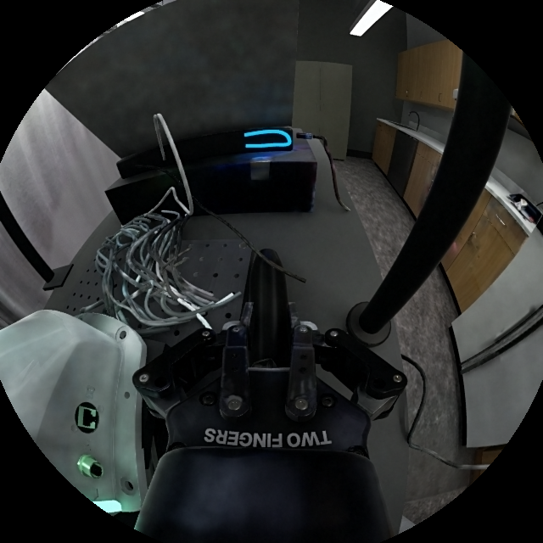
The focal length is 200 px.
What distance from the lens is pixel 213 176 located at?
279 millimetres

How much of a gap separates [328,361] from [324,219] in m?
0.251

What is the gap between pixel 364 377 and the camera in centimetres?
9.5

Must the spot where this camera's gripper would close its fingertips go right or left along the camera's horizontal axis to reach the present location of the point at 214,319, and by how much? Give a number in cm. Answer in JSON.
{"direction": "left", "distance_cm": 5.6}

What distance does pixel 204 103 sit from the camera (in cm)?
20.9

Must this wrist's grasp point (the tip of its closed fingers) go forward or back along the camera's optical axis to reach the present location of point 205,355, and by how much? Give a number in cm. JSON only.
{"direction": "back", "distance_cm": 5.3}

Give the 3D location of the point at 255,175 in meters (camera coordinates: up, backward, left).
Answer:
(0.143, -0.276, 0.023)

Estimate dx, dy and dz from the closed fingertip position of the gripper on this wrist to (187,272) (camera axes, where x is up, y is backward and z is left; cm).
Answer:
(3.3, -6.6, 10.2)

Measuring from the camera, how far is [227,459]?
2.9 cm

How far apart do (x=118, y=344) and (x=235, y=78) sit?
0.326m

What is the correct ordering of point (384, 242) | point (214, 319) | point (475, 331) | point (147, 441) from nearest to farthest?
1. point (147, 441)
2. point (214, 319)
3. point (475, 331)
4. point (384, 242)

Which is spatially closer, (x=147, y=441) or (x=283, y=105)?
(x=147, y=441)

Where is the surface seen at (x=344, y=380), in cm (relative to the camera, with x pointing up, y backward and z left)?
(-6.4, -10.2, -4.3)

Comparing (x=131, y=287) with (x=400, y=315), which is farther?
(x=400, y=315)

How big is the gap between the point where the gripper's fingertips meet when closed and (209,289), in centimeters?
8.5

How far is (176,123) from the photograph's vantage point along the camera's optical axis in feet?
0.778

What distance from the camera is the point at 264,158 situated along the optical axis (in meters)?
0.270

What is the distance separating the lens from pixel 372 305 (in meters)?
0.157

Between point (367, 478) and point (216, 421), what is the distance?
0.057 meters

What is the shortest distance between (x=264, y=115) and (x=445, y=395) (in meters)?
1.538

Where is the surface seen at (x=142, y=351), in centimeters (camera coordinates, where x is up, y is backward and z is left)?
(-6.6, -13.3, 10.6)

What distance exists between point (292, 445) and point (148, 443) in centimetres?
13.0

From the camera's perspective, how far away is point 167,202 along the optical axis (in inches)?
12.31

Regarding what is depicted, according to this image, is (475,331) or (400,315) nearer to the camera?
(475,331)

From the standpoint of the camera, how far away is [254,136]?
0.266 m

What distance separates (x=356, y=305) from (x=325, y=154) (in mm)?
538

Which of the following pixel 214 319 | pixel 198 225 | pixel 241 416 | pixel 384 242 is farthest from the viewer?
pixel 384 242
